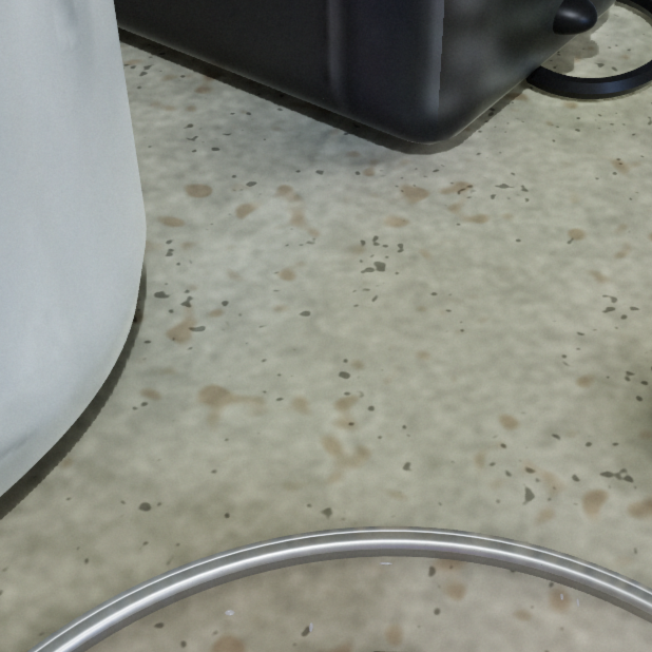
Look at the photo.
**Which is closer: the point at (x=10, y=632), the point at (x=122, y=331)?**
The point at (x=10, y=632) is in front.

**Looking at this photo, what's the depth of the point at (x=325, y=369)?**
314 millimetres or so.

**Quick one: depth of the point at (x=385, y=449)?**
Maybe 291 millimetres.

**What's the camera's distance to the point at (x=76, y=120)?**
It's about 243 millimetres away.

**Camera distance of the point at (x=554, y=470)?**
I'd say 284 millimetres.

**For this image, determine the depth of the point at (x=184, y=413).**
303 millimetres or so.

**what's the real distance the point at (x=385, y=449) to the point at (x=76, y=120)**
approx 115 millimetres

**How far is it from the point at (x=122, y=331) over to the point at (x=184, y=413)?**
Just about 28 millimetres.

